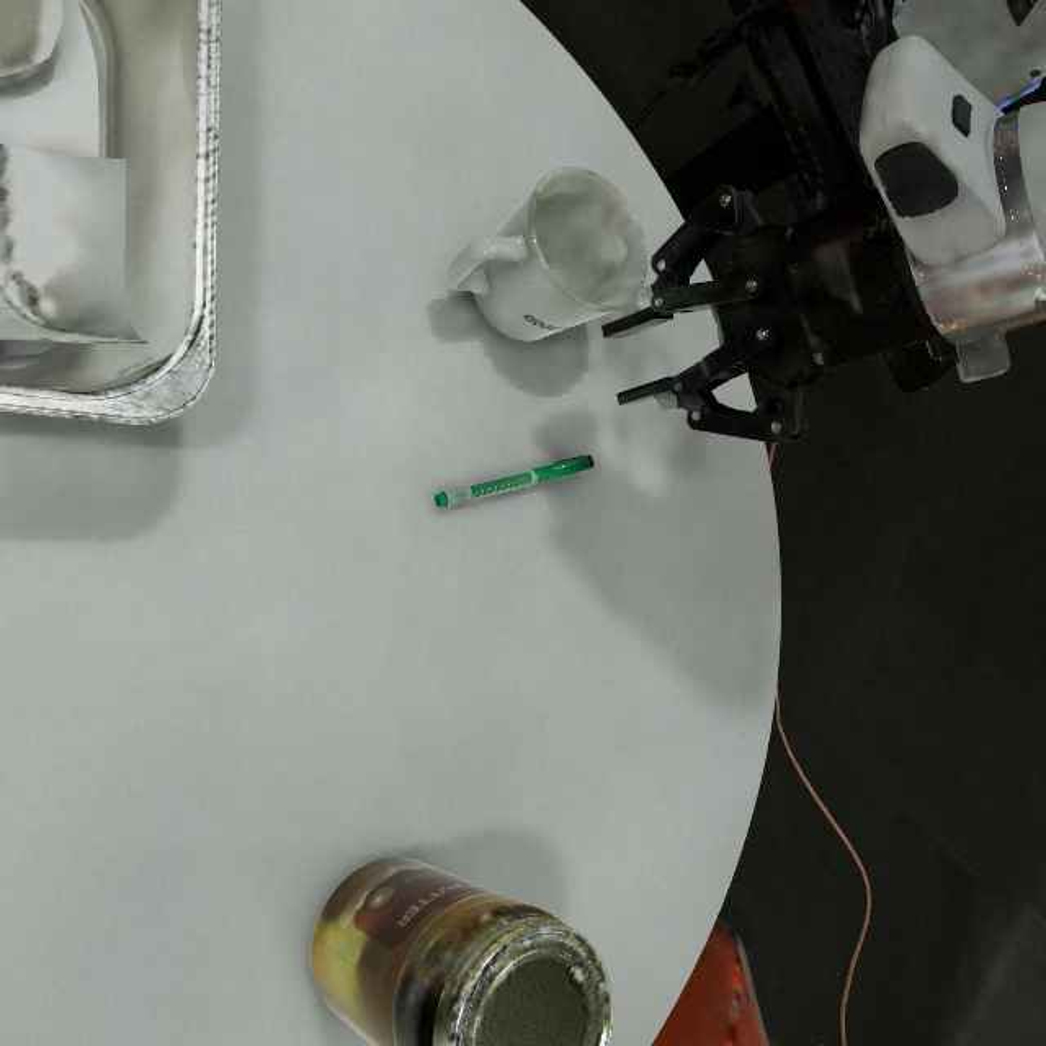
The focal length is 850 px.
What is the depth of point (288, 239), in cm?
51.5
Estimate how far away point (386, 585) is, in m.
0.517
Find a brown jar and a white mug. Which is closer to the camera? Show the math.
Brown jar: at (366, 966), depth: about 40.0 cm
White mug: at (581, 275), depth: about 59.9 cm
Compare the depths: 40.0 < 59.9
Closer: brown jar
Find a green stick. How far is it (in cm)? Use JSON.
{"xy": [471, 494], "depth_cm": 54.7}
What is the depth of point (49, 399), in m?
0.340
